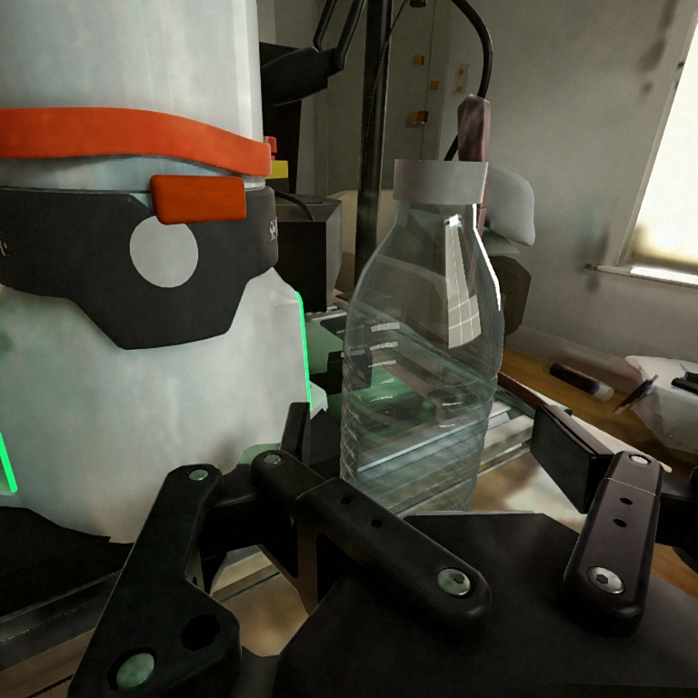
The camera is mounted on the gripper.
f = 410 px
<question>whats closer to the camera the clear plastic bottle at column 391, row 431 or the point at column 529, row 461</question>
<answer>The clear plastic bottle at column 391, row 431</answer>
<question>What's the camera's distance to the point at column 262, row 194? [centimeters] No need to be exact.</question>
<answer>~17 cm</answer>
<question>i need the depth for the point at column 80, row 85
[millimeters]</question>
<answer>~121 mm</answer>
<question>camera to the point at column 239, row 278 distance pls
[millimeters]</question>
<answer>~166 mm</answer>
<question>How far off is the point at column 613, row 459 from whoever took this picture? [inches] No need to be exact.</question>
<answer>~4 in</answer>
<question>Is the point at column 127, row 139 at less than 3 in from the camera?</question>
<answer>No</answer>
